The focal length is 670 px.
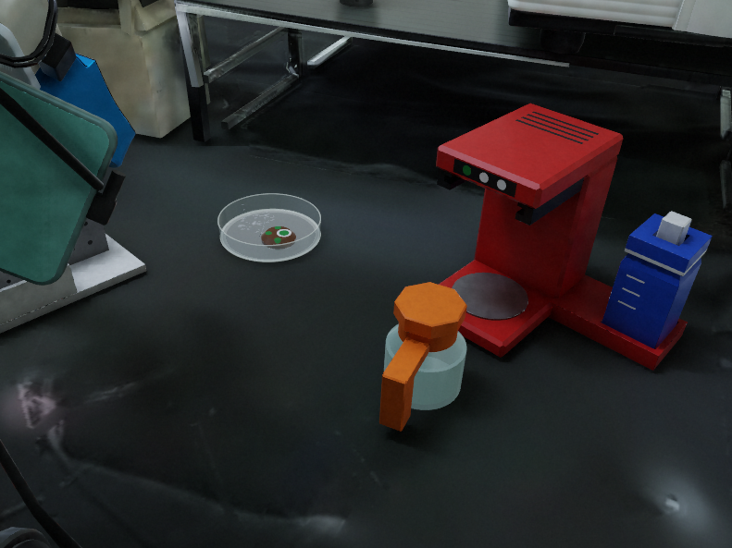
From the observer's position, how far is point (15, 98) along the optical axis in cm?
27.2

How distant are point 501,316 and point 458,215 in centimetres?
18.6

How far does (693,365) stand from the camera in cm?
50.0

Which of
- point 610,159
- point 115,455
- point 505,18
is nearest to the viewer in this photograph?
point 115,455

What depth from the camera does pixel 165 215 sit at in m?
0.653

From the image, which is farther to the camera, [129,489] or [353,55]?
[353,55]

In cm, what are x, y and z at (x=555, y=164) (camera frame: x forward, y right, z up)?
(44.5, 12.7, 7.3)

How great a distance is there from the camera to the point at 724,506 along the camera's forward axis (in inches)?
15.58

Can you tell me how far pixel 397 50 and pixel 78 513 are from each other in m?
0.908

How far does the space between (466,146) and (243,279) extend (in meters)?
0.225

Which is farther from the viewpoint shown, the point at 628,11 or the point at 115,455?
the point at 628,11

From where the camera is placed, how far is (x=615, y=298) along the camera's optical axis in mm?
496

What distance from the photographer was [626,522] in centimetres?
38.5

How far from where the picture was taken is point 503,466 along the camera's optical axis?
41.8 centimetres

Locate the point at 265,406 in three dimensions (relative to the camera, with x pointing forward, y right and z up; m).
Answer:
(0.455, -0.068, -0.090)

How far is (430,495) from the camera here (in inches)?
15.69

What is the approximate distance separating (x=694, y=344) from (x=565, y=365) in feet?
0.377
